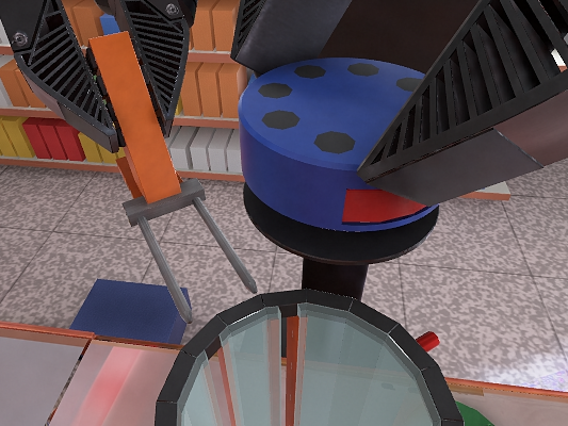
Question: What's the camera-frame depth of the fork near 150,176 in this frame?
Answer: about 7.2 inches

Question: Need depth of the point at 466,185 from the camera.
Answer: about 3.5 inches

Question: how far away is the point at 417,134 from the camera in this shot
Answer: about 3.0 inches

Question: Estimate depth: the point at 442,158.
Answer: about 2.9 inches

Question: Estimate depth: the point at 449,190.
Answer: about 3.5 inches

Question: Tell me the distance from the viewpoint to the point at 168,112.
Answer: about 7.1 inches

